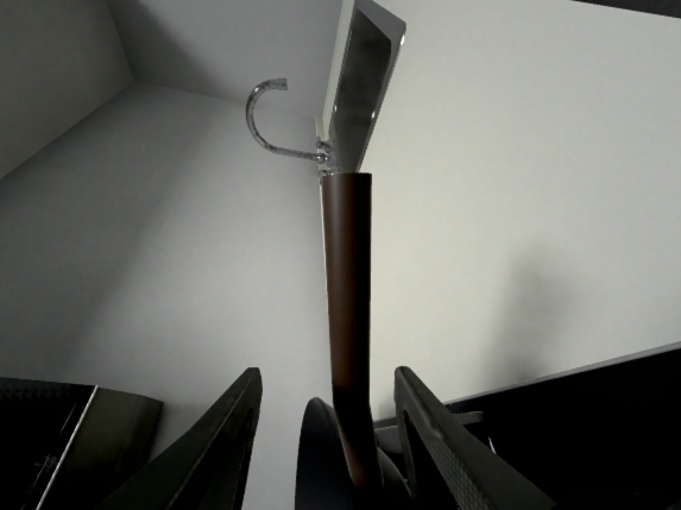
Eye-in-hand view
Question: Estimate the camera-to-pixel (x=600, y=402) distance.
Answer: 11.5 cm

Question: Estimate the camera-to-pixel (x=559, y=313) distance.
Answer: 14.0 cm

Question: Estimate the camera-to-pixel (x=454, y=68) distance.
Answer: 25.0 cm

